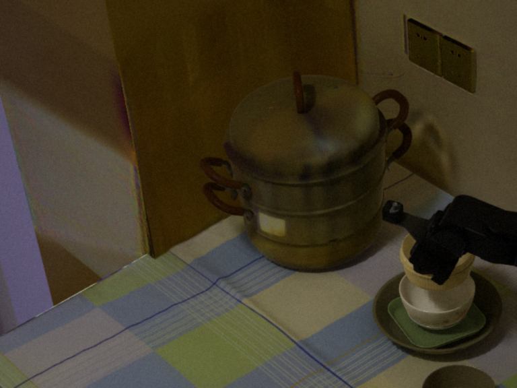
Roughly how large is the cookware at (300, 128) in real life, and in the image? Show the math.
Real span ≈ 26.1 cm
Edge pixels: (231, 117), (384, 143)
Apparent span = √((384 - 231)² + (143 - 117)²) = 155 px
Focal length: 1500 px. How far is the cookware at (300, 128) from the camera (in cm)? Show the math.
Depth = focal length · real span / apparent span = 1500 · 26.1 / 155 = 252.6 cm
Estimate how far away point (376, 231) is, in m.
2.602
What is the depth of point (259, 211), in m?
2.532
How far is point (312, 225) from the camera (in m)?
2.509
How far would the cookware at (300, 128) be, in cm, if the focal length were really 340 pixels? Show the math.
Depth = focal length · real span / apparent span = 340 · 26.1 / 155 = 57.3 cm
